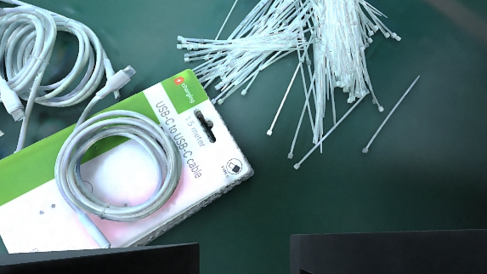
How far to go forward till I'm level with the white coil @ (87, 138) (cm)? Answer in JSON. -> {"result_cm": 8.2}
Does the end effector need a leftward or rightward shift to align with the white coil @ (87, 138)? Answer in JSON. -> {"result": "left"}
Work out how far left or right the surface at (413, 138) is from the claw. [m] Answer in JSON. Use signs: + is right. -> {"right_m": 0.171}
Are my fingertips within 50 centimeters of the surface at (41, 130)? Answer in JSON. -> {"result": true}
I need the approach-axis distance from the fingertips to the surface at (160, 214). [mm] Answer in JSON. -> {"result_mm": 92}
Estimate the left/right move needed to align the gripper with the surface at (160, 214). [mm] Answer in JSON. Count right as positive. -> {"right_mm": -64}
